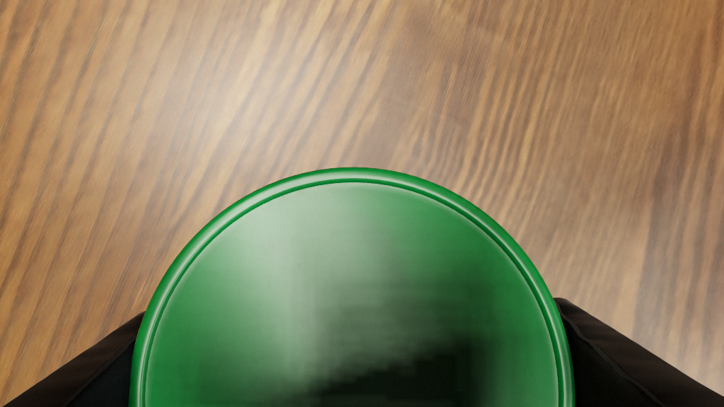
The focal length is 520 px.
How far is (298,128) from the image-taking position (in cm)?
19.4

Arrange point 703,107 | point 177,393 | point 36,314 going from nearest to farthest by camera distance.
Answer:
point 177,393, point 36,314, point 703,107

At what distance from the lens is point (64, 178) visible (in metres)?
0.188

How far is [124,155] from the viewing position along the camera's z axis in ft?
0.625

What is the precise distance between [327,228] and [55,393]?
4.2cm

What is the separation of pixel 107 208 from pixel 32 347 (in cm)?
5.4

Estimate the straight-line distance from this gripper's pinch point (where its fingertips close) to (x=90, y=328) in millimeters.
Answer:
130

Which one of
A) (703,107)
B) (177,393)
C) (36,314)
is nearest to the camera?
(177,393)

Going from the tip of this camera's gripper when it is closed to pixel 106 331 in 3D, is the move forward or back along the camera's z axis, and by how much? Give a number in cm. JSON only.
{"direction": "forward", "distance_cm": 8.7}

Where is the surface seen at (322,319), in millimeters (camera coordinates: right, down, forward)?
(-6, 18, 79)

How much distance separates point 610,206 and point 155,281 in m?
0.171

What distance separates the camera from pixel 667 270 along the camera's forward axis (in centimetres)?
19.4

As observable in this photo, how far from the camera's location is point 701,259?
195 mm

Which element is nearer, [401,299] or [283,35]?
[401,299]

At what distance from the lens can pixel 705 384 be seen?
0.189 m

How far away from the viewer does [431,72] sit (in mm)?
199

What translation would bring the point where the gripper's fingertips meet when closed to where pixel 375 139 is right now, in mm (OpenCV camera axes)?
(7, -48, 100)

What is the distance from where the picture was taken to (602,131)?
0.654 feet

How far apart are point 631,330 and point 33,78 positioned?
24.1cm

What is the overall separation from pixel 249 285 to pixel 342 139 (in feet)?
0.398

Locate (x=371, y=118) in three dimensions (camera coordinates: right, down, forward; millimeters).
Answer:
(4, -32, 196)

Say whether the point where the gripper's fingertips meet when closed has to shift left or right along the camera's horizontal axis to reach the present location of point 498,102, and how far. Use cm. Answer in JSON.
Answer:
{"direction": "right", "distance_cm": 5.4}

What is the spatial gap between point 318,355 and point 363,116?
0.430 feet

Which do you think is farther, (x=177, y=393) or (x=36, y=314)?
(x=36, y=314)

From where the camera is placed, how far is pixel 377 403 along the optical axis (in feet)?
0.252

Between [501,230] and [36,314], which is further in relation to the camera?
[36,314]

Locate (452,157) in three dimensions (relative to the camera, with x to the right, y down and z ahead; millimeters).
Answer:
(34, -18, 196)
